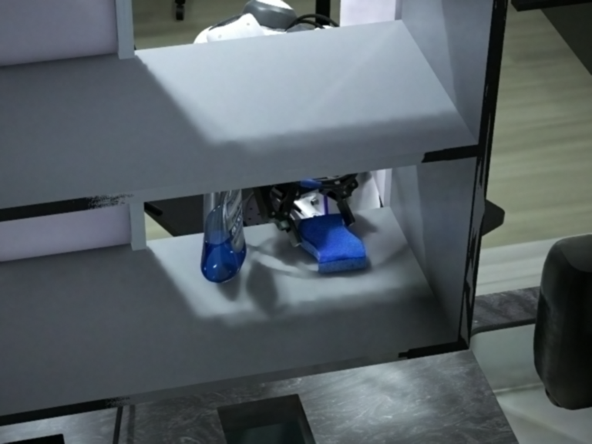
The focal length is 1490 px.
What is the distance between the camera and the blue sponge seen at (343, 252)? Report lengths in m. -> 2.10 m.
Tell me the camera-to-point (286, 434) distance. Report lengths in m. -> 2.78 m.
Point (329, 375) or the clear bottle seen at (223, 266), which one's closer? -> The clear bottle seen at (223, 266).
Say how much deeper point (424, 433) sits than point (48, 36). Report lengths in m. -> 0.60 m.
